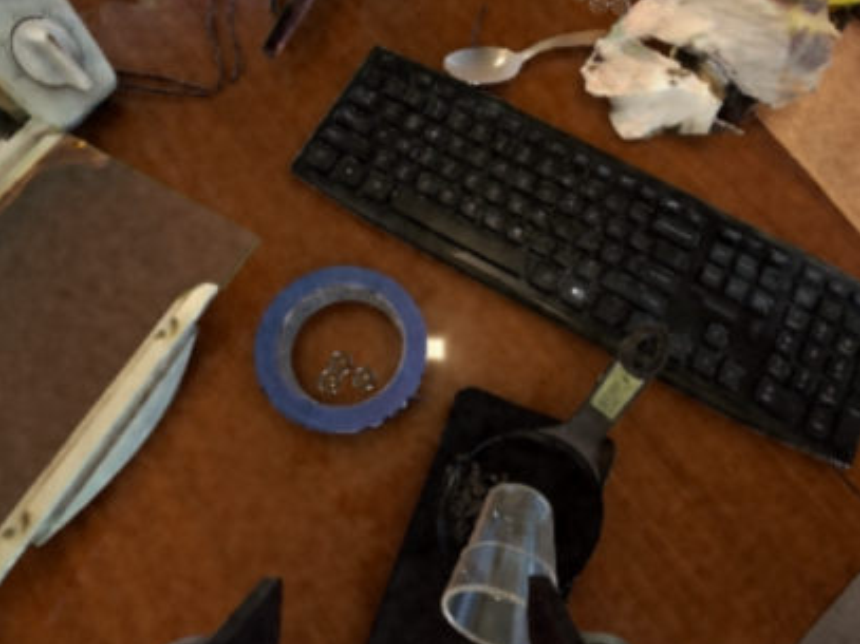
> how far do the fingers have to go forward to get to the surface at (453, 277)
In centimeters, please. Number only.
15
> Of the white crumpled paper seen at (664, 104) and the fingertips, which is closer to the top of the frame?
the white crumpled paper seen at (664, 104)
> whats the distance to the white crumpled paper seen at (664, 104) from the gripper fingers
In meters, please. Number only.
0.38
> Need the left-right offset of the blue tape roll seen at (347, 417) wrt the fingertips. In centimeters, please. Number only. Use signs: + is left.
4
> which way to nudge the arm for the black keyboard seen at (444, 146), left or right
right
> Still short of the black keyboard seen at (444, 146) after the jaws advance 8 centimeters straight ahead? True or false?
true
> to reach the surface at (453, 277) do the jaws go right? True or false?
true
